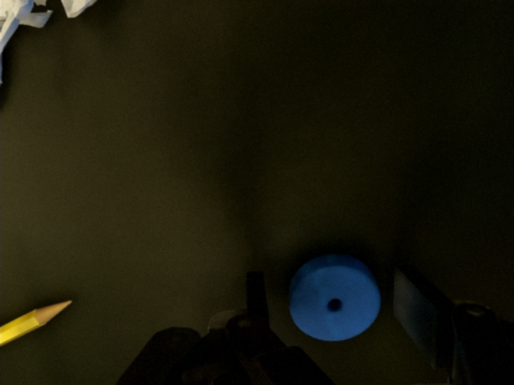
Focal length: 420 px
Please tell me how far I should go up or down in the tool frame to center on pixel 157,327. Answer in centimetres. In the end effector's frame, the vertical correction needed to align with pixel 157,327 is 2.4 cm down.
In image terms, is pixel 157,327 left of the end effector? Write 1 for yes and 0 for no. 1
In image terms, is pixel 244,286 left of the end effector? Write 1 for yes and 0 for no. 1
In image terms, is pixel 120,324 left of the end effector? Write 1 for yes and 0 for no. 1
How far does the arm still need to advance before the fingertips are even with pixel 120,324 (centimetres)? Only counting the approach direction, pixel 120,324 is forward of the fingertip plane by 1.0 cm.
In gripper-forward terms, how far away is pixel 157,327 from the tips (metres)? The fingertips would come level with pixel 157,327 after a forward move of 0.011 m.
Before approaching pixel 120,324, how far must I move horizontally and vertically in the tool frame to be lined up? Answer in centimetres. To center pixel 120,324 on the tool axis, the gripper moves 8.9 cm left and 2.2 cm down.
